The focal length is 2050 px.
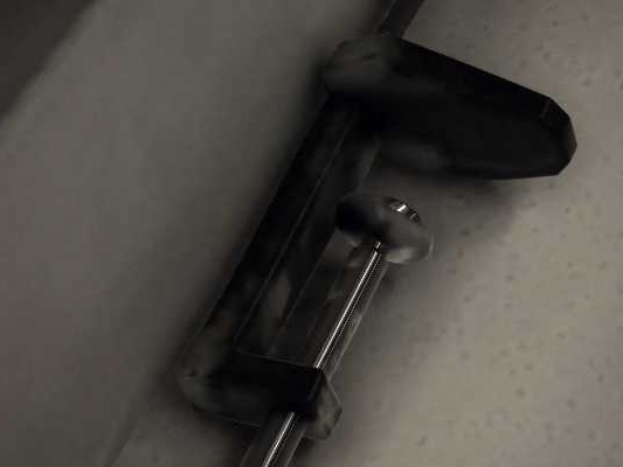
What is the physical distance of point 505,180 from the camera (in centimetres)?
42.6

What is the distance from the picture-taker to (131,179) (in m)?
0.36

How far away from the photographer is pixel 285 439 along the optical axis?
1.254 ft

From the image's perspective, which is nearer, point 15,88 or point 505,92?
point 15,88

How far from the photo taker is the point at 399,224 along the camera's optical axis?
15.87 inches

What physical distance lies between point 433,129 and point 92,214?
0.10 meters

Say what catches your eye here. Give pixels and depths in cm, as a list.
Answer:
- black clamp mount (379, 74): 41.4 cm

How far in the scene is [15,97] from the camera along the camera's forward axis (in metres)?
0.32

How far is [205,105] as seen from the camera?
0.38 meters

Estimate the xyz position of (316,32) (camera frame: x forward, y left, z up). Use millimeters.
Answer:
(423, -1, 42)

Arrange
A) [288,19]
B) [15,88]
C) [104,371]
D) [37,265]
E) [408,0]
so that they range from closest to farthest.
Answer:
1. [15,88]
2. [37,265]
3. [104,371]
4. [288,19]
5. [408,0]

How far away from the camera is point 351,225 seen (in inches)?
16.09

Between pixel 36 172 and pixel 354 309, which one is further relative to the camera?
pixel 354 309

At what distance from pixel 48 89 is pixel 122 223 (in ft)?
0.15

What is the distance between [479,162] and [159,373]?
0.08m

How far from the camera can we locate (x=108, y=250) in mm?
364

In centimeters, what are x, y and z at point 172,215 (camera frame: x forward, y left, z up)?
(38.5, 2.6, 0.3)
